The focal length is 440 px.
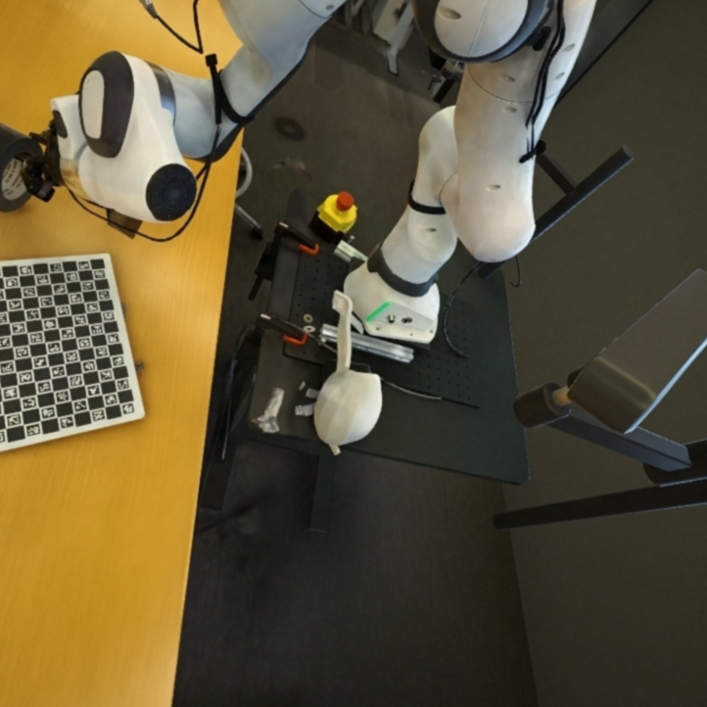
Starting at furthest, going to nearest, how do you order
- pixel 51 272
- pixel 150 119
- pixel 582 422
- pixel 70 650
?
pixel 51 272
pixel 70 650
pixel 150 119
pixel 582 422

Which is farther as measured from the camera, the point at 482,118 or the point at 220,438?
the point at 220,438

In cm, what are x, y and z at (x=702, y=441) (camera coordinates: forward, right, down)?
(39.2, 30.7, 7.7)

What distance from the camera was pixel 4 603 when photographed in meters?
0.549

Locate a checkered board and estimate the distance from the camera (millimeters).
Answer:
(32, 337), 670 millimeters

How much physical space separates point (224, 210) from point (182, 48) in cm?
49.7

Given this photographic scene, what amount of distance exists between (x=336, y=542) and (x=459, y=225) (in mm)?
1470

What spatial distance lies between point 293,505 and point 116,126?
1.514 m

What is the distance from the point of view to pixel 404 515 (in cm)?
193.2

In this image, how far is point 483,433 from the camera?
3.150 ft

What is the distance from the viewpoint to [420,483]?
203.2 cm

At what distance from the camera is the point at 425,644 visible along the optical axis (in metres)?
1.744

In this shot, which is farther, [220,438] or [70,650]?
[220,438]

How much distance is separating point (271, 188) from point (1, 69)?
1593 millimetres

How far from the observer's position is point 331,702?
60.17 inches

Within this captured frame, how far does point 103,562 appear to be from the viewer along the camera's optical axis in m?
0.607

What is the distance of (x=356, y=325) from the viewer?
2.866 ft

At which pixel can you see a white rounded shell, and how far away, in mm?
[339,415], 700 mm

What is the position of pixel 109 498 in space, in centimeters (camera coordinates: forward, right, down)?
(64.0, -35.1, 20.9)
